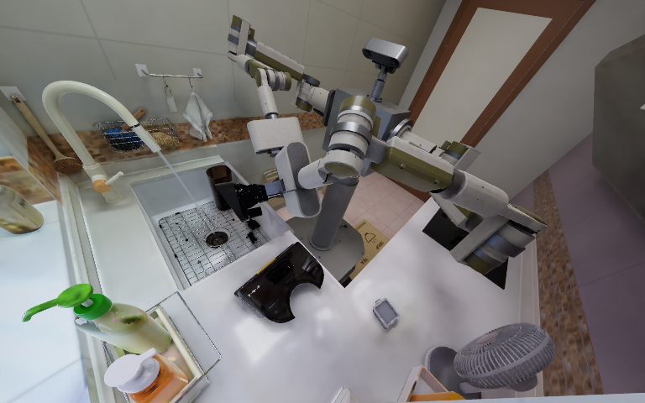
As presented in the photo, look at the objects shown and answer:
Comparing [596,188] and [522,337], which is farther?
[596,188]

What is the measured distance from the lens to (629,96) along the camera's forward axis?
0.633 metres

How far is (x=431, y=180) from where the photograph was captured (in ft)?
0.882

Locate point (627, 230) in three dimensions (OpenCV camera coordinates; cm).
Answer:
(112.8, 10.7, 69.4)

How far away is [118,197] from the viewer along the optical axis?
771 mm

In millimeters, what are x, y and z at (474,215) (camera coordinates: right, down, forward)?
(347, 32, 430)

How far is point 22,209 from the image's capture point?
50.3 cm

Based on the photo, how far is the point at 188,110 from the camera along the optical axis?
2.820 feet

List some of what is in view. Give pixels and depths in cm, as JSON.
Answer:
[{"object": "white faucet", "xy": [55, 94], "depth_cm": 51.2}, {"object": "green dish soap bottle", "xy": [129, 331], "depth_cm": 32.6}]

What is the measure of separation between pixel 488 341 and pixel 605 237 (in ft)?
2.675

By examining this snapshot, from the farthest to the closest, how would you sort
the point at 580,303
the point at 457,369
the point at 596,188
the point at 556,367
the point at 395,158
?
the point at 596,188 → the point at 580,303 → the point at 556,367 → the point at 457,369 → the point at 395,158

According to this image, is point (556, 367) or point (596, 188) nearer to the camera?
point (556, 367)

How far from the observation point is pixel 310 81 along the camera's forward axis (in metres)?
0.909

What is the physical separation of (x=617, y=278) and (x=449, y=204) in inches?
26.16

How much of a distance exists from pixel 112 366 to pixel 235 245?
2.477ft

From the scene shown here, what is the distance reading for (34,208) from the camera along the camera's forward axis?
541 mm

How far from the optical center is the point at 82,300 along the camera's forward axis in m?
0.262

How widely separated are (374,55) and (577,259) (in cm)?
116.6
